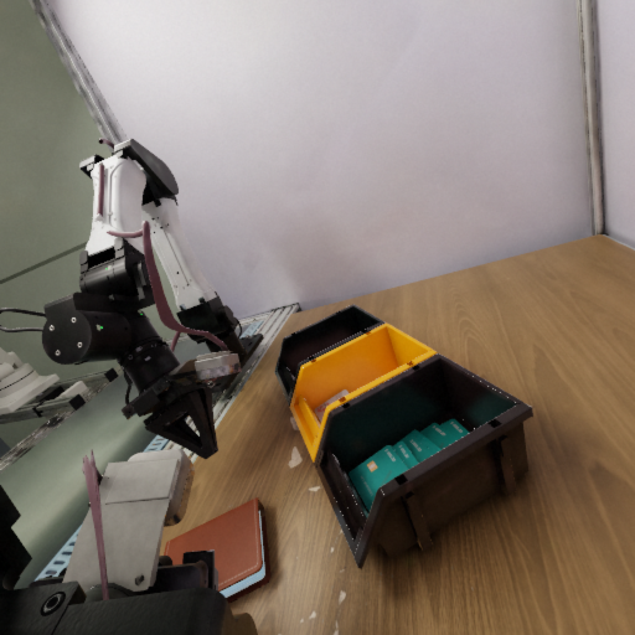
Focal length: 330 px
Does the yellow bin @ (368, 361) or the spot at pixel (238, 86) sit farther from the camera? The spot at pixel (238, 86)
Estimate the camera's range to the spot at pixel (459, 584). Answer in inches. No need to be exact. Approximately 10 inches
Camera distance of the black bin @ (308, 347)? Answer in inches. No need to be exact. Approximately 23 inches
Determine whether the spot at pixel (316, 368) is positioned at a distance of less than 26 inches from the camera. Yes
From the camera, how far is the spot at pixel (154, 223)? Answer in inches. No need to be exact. Approximately 23 inches
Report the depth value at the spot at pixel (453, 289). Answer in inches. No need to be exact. Approximately 27 inches
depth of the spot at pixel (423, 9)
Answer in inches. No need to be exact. Approximately 25 inches
